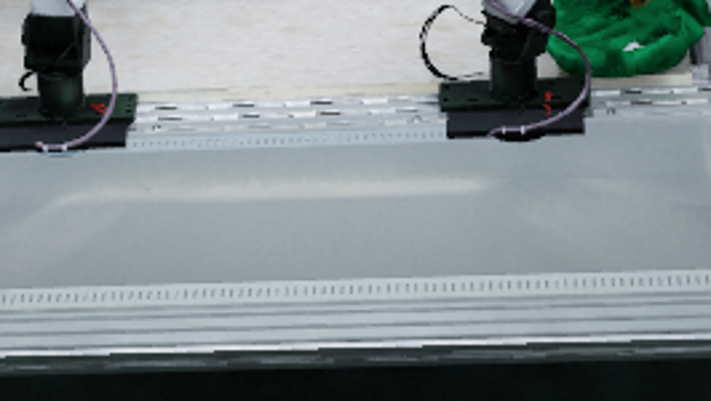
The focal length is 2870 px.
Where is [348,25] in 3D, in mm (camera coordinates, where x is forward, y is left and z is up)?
(4068, 9, 248)

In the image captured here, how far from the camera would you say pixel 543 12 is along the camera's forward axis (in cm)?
375.8

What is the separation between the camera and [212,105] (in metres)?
3.894

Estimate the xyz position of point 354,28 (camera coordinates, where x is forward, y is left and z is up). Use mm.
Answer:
(4060, 2, 244)

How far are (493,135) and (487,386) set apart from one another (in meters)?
0.961

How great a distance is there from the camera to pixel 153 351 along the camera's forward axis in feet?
11.132

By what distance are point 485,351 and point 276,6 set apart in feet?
2.992

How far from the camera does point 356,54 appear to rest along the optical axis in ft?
13.096

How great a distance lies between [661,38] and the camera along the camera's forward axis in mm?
3859

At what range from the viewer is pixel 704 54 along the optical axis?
404.8cm

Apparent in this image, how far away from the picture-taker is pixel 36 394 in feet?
15.400

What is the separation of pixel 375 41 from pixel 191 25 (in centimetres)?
27.5

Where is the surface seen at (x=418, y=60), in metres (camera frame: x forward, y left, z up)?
(3.968, -0.087, 0.194)

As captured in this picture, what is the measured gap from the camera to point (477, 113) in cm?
380.6

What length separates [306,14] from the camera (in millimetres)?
4103
